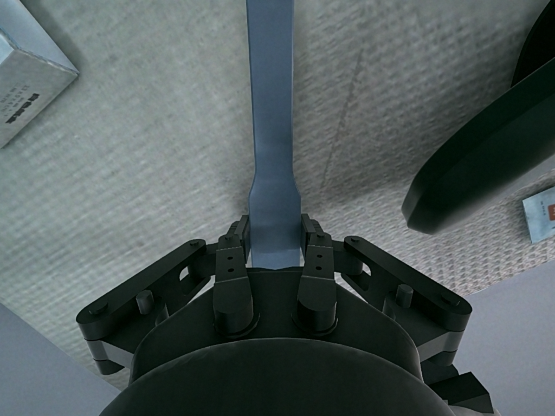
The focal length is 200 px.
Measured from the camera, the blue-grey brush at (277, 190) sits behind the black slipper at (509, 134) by 6.0 centimeters.
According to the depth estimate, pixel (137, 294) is 7.6 centimeters from the camera.
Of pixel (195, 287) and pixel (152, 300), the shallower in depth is pixel (152, 300).
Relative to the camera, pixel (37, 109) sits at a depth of 14.9 centimeters.
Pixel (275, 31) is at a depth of 10.2 centimeters.
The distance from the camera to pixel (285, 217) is 14.4 centimeters.
